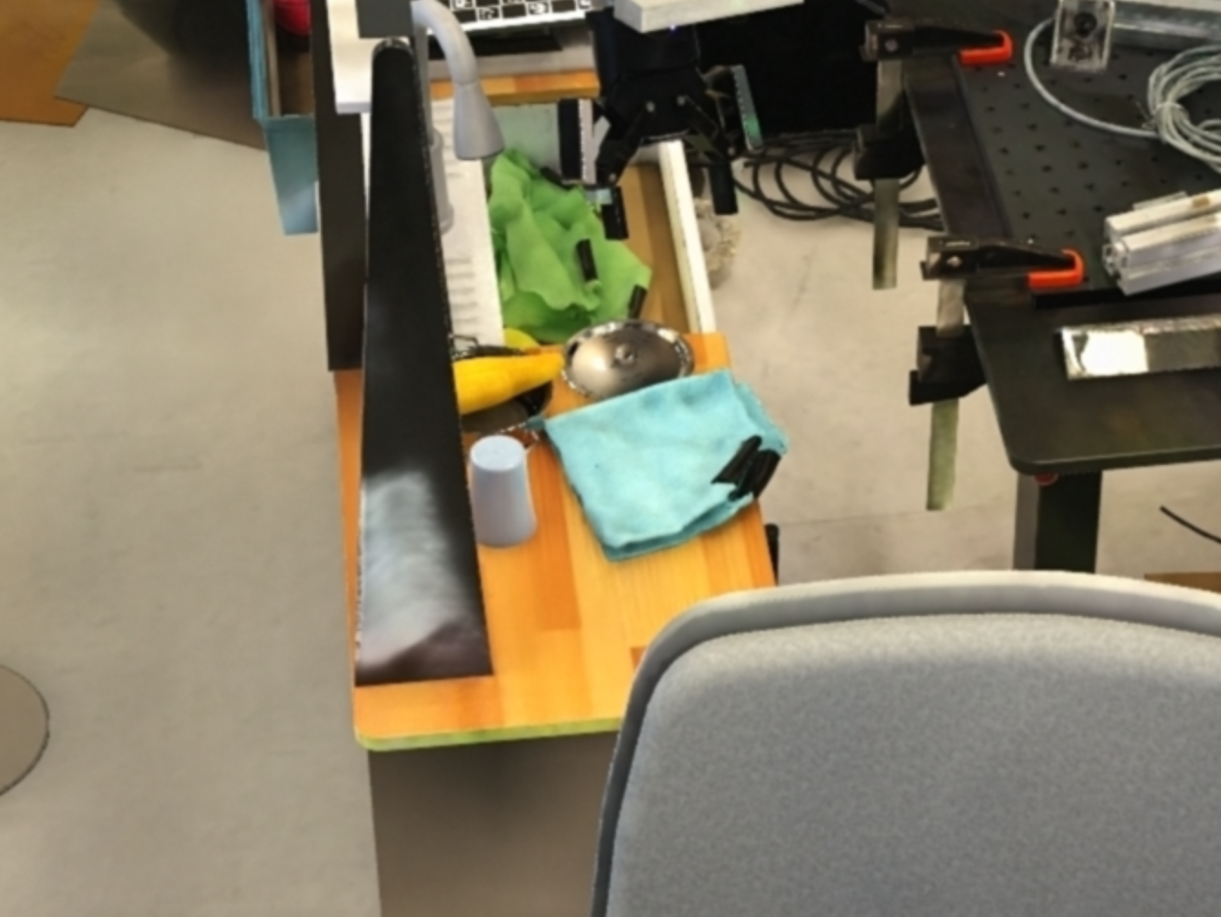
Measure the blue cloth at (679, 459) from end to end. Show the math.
Physical size ≈ 15.9 cm
Endpoints: (574, 495), (778, 427)
Size in pixels = √((778 − 574)² + (495 − 427)²) = 215 px
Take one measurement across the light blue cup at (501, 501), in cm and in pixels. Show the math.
Physical size ≈ 7.8 cm
Endpoints: (492, 436), (508, 546)
Size in pixels = √((508 − 492)² + (546 − 436)²) = 111 px
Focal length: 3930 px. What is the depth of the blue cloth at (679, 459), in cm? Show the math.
Depth = focal length × physical size / size in pixels = 3930 × 15.9 / 215 = 290.6 cm
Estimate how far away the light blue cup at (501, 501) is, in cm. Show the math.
Depth = focal length × physical size / size in pixels = 3930 × 7.8 / 111 = 276.2 cm
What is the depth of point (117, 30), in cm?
421.3
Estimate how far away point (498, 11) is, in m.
3.157
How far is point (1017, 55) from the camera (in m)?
2.858
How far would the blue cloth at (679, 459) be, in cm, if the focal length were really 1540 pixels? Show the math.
Depth = focal length × physical size / size in pixels = 1540 × 15.9 / 215 = 113.9 cm
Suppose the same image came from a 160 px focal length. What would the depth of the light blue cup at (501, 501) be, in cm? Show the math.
Depth = focal length × physical size / size in pixels = 160 × 7.8 / 111 = 11.2 cm
